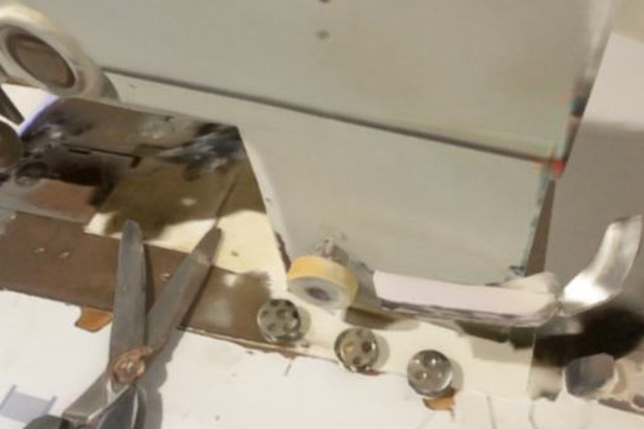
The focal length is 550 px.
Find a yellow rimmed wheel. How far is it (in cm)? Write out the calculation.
Pixel: (301, 279)
Edge pixels: (288, 271), (355, 294)
Size in pixels = √((355 - 288)² + (294 - 271)²) = 71 px
True size ≈ 3.6 cm
Depth = focal length · true size / size in pixels = 550 · 3.6 / 71 = 27.9 cm
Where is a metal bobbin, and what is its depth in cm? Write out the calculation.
Pixel: (428, 367)
Edge pixels: (429, 349), (429, 398)
Size in pixels = 398 - 349 = 49 px
True size ≈ 2.6 cm
Depth = focal length · true size / size in pixels = 550 · 2.6 / 49 = 29.2 cm
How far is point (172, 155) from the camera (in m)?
0.412
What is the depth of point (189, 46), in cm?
21.3
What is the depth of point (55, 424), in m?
0.289
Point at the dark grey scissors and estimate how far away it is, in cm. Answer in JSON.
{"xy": [135, 347], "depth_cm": 31.4}
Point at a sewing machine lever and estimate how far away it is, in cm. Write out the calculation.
Pixel: (609, 266)
Edge pixels: (395, 312), (637, 259)
Size in pixels = √((637 - 395)² + (312 - 259)²) = 248 px
True size ≈ 10.8 cm
Depth = focal length · true size / size in pixels = 550 · 10.8 / 248 = 24.0 cm
